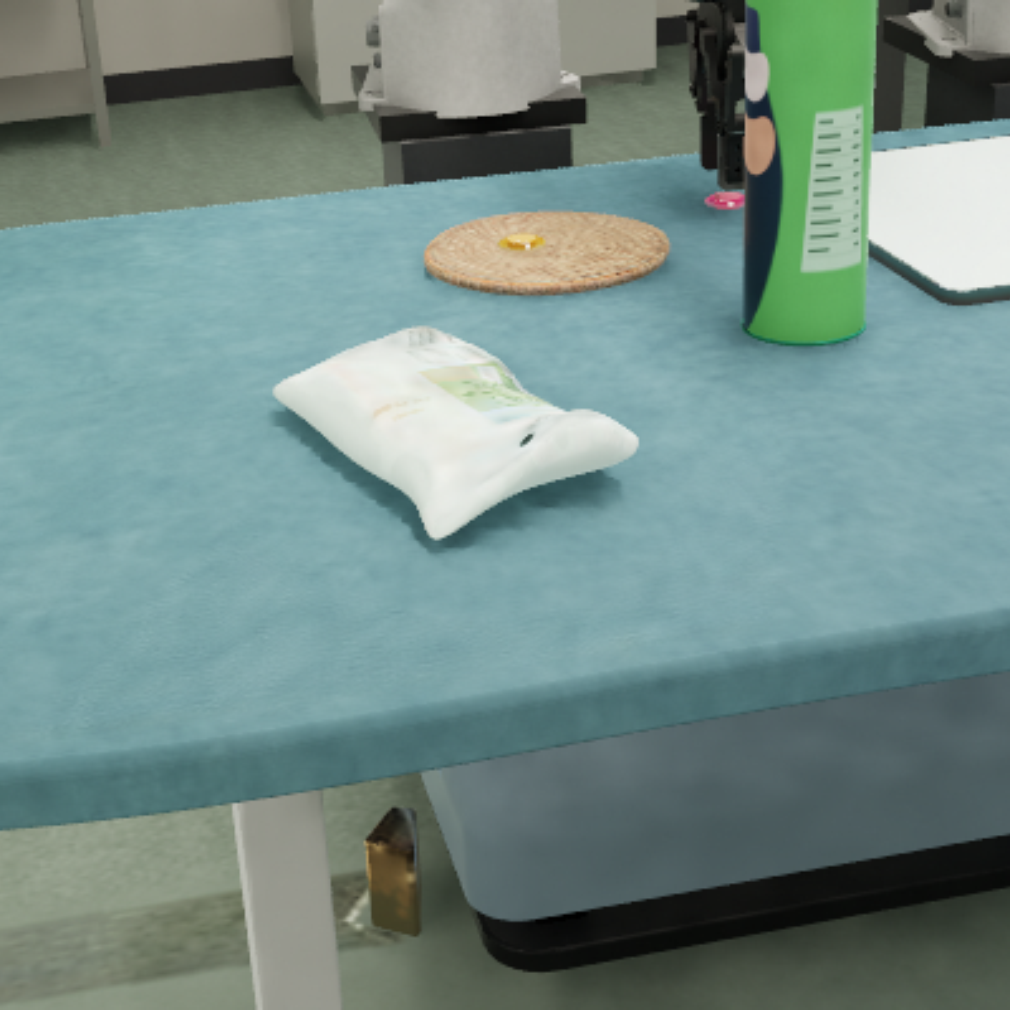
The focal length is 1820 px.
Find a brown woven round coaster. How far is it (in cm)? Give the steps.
Location: (592, 238)
Edges: (424, 253), (669, 253)
Apparent size = 669 - 424 = 245 px
True size ≈ 15.6 cm
Distance from the camera = focal length · true size / apparent size = 1820 · 15.6 / 245 = 115.9 cm
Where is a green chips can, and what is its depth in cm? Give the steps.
Location: (791, 188)
Edges: (745, 171), (870, 173)
Apparent size = √((870 - 745)² + (173 - 171)²) = 125 px
True size ≈ 6.6 cm
Distance from the camera = focal length · true size / apparent size = 1820 · 6.6 / 125 = 96.1 cm
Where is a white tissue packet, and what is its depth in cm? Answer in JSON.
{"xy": [395, 422], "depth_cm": 86.1}
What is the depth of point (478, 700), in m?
0.69
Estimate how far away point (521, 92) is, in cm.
146.9
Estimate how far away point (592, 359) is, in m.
1.00
